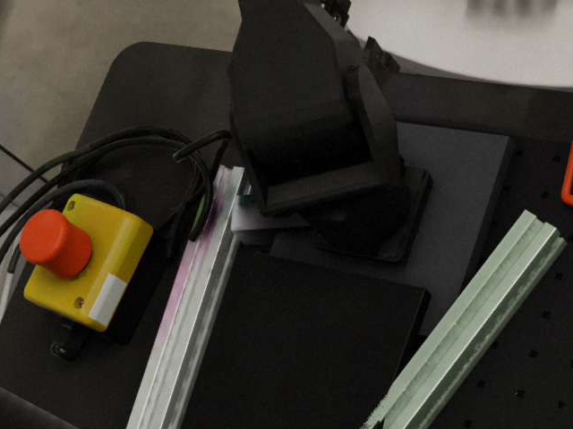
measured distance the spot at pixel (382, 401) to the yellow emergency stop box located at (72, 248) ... 9.5 inches
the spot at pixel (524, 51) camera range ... 45.5 inches
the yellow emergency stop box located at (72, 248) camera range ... 37.7 inches
